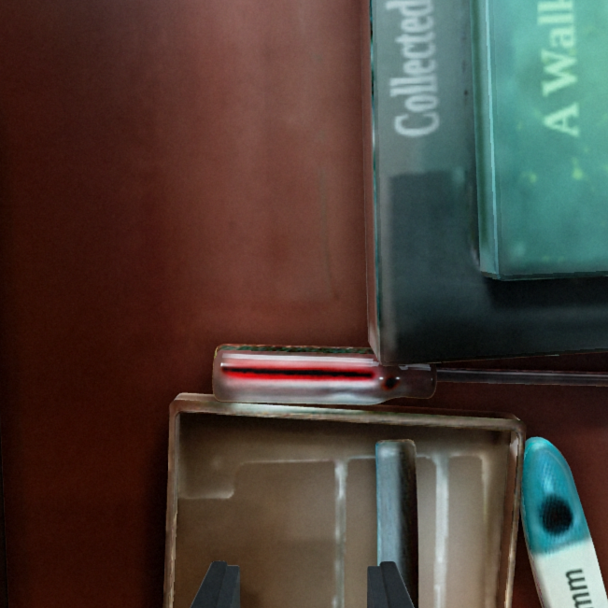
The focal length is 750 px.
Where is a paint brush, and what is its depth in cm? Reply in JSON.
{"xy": [561, 544], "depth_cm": 19.9}
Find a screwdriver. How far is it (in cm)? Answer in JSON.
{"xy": [282, 382], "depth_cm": 18.7}
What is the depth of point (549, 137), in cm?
14.9
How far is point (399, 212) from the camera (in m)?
0.166
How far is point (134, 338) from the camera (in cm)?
20.1
